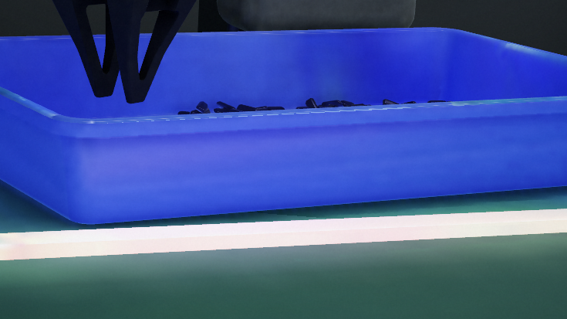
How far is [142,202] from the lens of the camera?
3.176 feet

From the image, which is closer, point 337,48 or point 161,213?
point 161,213

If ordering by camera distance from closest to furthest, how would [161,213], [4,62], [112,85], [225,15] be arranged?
[161,213], [112,85], [4,62], [225,15]

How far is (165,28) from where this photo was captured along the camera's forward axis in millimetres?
1101

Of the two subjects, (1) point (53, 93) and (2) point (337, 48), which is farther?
(2) point (337, 48)

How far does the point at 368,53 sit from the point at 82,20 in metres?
0.321

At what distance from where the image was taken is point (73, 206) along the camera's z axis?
0.955 metres

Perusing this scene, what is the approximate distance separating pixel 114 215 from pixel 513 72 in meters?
0.447

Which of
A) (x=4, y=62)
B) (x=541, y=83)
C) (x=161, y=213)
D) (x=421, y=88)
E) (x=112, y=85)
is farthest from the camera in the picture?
(x=421, y=88)

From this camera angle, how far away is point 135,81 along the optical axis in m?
1.093

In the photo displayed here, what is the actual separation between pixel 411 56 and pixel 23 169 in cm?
44.8

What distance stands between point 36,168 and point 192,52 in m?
0.305

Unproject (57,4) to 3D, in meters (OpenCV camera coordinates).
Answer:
(-0.141, -0.096, 1.090)

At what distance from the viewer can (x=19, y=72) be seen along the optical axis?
1205 millimetres

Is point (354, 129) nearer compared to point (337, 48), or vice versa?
point (354, 129)

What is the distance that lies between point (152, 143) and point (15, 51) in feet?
0.914

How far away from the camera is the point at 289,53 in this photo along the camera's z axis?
1314mm

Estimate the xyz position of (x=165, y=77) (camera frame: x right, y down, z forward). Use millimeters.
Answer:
(-85, -59, 1262)

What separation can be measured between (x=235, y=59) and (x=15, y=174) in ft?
1.004

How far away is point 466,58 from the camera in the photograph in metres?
1.360

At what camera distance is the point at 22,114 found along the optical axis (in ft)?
3.174

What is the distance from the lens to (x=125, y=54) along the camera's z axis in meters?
1.077

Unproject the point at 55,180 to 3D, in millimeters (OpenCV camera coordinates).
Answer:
(-126, 11, 966)
